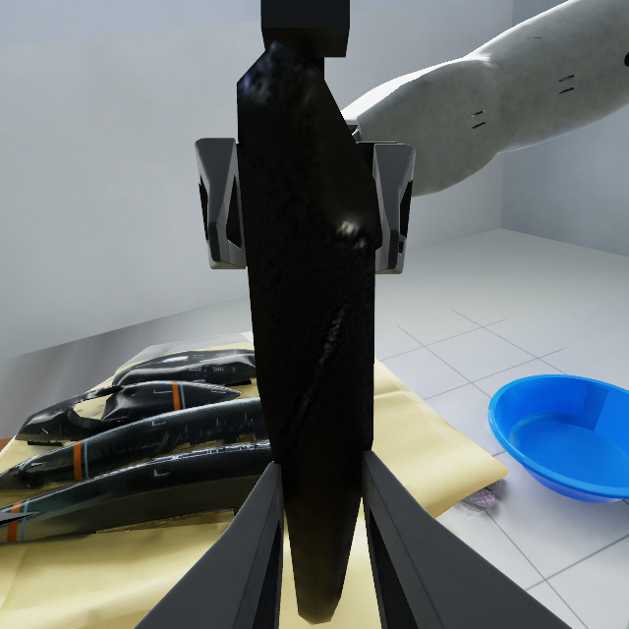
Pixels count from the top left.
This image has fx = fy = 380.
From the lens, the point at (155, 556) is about 29.7 centimetres away.
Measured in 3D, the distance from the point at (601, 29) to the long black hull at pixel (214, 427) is 49.7 centimetres.
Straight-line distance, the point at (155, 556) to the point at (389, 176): 32.2 centimetres.
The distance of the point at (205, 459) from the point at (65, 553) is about 12.0 centimetres.
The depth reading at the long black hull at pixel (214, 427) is 42.1 centimetres.
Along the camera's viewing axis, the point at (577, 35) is 29.8 centimetres out.
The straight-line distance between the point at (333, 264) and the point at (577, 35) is 36.1 centimetres.
